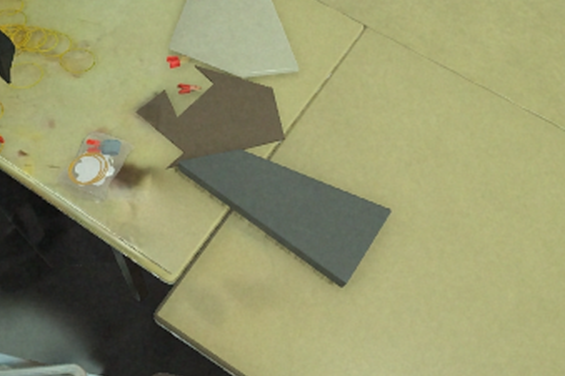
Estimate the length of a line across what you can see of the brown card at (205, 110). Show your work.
True size ~ 18.1 cm
Endpoints: (151, 124), (274, 94)
Size in the image = sqrt((274 - 151)**2 + (124 - 94)**2) = 127 px
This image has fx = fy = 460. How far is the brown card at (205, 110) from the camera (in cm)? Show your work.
Distance = focal length * true size / size in the image = 460 * 18.1 / 127 = 65.6 cm
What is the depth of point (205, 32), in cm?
71.3
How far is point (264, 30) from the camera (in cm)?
73.7
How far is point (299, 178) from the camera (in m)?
0.589
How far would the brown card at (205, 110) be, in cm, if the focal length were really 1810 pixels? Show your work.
Distance = focal length * true size / size in the image = 1810 * 18.1 / 127 = 258.0 cm
